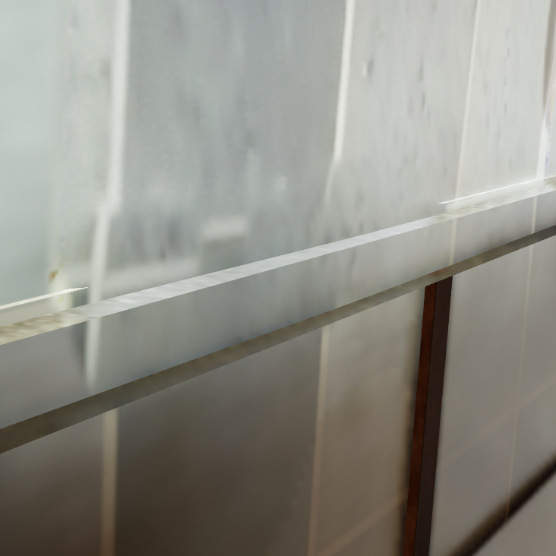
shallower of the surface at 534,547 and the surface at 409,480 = the surface at 409,480
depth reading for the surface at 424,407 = 46 centimetres
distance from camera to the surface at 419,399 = 46 centimetres
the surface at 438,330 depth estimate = 46 centimetres
